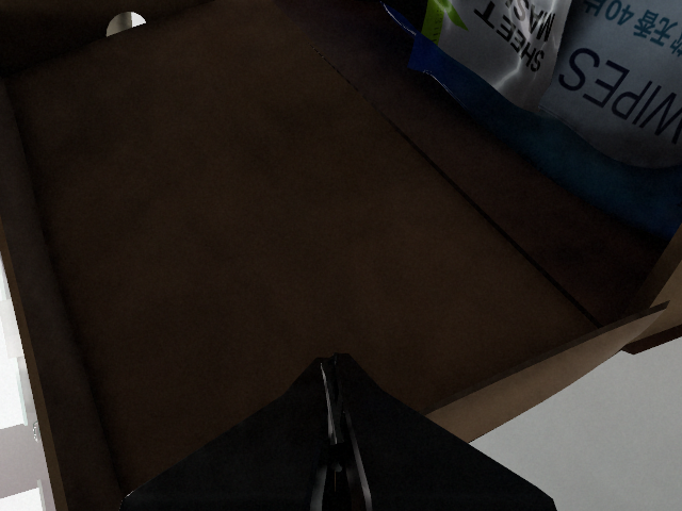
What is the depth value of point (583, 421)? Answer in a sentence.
I'd estimate 33.5 centimetres.
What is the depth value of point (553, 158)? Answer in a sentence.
I'd estimate 26.6 centimetres.
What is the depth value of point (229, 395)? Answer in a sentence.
I'd estimate 20.0 centimetres.
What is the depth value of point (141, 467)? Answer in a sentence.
I'd estimate 18.8 centimetres.
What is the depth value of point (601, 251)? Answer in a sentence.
I'd estimate 23.2 centimetres.
